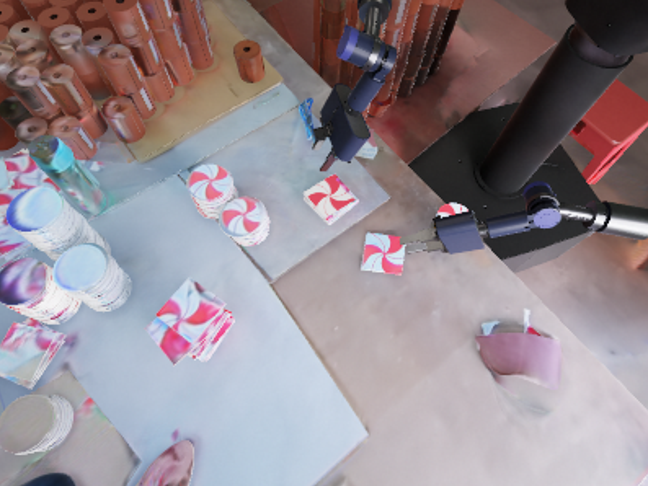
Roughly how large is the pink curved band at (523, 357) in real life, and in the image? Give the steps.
Real size ≈ 18.4 cm
Edge pixels: (478, 347), (561, 366)
Apparent size = √((561 − 478)² + (366 − 347)²) = 85 px
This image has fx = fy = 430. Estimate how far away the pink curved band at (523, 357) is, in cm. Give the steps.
Depth = focal length × real size / apparent size = 430 × 18.4 / 85 = 93.1 cm
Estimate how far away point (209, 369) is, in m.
0.93
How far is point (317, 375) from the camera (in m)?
0.93
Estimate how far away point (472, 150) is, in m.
1.56
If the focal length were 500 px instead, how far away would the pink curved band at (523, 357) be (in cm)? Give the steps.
Depth = focal length × real size / apparent size = 500 × 18.4 / 85 = 108.2 cm
